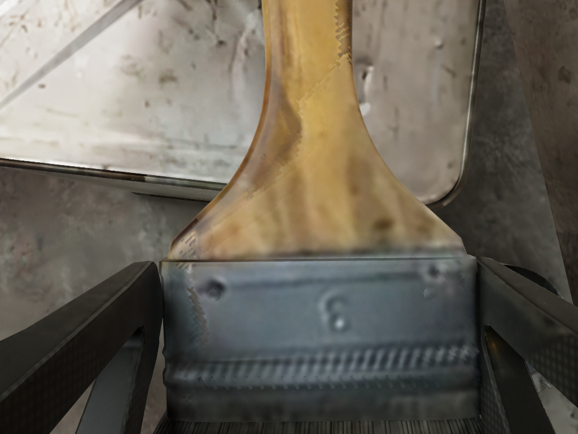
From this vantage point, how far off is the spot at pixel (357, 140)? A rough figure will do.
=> Approx. 0.09 m
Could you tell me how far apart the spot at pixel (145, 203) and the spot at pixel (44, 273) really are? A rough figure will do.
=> Approx. 0.12 m
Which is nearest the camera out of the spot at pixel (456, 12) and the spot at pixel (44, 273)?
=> The spot at pixel (456, 12)
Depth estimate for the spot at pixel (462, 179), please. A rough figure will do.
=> Approx. 0.19 m
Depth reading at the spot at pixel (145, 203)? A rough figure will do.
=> Approx. 0.45 m
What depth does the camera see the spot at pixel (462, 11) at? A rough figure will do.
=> Approx. 0.19 m
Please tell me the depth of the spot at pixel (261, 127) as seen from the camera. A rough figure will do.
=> Approx. 0.09 m
